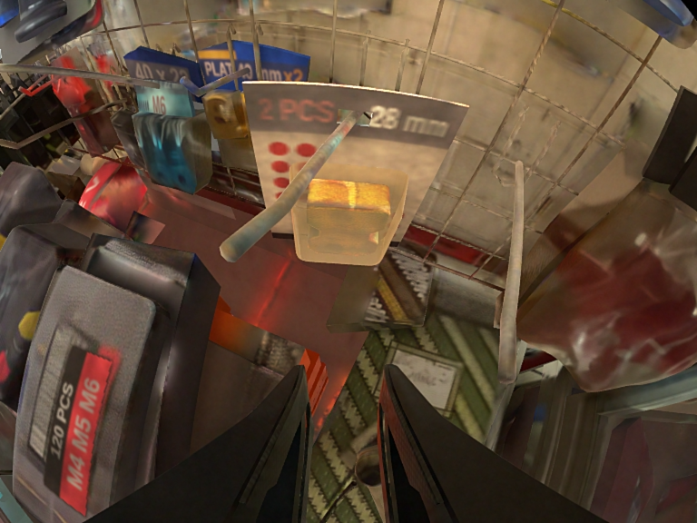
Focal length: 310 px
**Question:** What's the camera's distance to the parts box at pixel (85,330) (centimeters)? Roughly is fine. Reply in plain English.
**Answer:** Along the camera's viewing axis, the parts box at pixel (85,330) is 9 cm out.

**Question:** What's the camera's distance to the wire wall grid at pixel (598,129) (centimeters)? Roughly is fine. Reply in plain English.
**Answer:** Along the camera's viewing axis, the wire wall grid at pixel (598,129) is 11 cm out.

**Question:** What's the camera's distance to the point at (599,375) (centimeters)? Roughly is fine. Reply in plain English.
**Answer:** Along the camera's viewing axis, the point at (599,375) is 18 cm out.

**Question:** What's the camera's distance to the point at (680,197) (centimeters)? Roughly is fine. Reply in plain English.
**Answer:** Along the camera's viewing axis, the point at (680,197) is 7 cm out.

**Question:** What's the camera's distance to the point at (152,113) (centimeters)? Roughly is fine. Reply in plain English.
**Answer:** Along the camera's viewing axis, the point at (152,113) is 19 cm out.

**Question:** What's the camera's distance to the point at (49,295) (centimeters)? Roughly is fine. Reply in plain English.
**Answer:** Along the camera's viewing axis, the point at (49,295) is 9 cm out.

